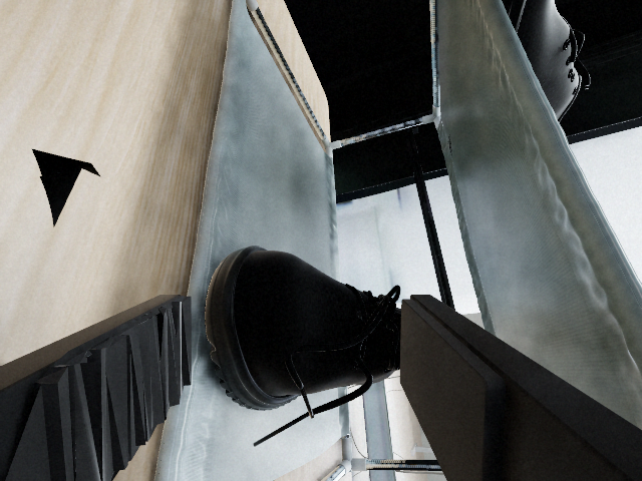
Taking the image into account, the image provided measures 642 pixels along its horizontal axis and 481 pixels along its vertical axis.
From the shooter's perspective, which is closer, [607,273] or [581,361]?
[607,273]

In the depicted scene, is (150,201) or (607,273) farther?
(150,201)

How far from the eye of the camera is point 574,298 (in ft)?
0.433

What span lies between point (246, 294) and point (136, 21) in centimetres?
17.4

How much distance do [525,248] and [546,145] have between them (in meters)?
0.077

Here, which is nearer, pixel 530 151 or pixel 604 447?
pixel 604 447

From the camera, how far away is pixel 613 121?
1.104 m

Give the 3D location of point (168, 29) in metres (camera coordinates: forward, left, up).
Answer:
(0.193, 0.103, 0.142)

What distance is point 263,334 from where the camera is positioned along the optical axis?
137mm

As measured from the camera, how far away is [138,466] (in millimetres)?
125

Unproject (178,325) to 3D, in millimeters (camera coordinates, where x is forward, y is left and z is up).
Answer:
(80, 40, -24)

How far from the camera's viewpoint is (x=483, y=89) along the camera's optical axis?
205mm

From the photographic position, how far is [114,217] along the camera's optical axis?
136mm

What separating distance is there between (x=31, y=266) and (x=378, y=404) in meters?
1.724

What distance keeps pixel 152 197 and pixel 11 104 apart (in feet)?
0.203

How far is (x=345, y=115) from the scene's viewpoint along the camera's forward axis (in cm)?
171.9

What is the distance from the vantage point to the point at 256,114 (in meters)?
0.277
